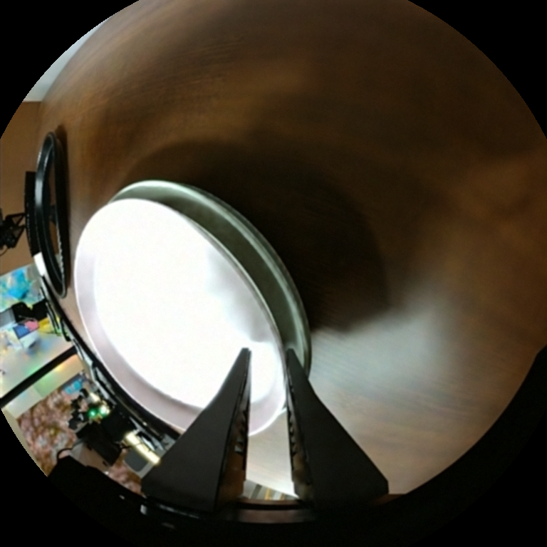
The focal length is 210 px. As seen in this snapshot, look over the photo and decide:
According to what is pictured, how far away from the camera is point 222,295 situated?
0.357 feet

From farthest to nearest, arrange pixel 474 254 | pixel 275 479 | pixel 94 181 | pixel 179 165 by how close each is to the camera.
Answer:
1. pixel 275 479
2. pixel 94 181
3. pixel 179 165
4. pixel 474 254

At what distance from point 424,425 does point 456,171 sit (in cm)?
18.3

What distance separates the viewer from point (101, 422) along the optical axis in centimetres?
23.1

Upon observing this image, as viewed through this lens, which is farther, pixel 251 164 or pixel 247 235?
pixel 251 164

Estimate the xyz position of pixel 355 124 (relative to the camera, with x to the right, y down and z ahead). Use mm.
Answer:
(38, -69, 75)

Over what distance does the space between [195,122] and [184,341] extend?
14.1 centimetres

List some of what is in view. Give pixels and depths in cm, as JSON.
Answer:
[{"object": "black round tray", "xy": [55, 212], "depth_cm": 23.6}]

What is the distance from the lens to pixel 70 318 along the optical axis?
378mm

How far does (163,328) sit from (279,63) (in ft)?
0.59

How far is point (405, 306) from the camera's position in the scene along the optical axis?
3.66 inches

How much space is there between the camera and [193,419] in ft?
0.47

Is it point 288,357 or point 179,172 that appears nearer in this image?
point 288,357

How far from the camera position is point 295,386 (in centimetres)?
7.2

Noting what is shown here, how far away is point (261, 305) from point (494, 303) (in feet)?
0.43

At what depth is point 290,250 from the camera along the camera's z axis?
0.11 metres

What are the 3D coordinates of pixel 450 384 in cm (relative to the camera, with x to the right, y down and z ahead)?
(12.1, 7.6, 9.3)

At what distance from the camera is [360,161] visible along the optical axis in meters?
0.08
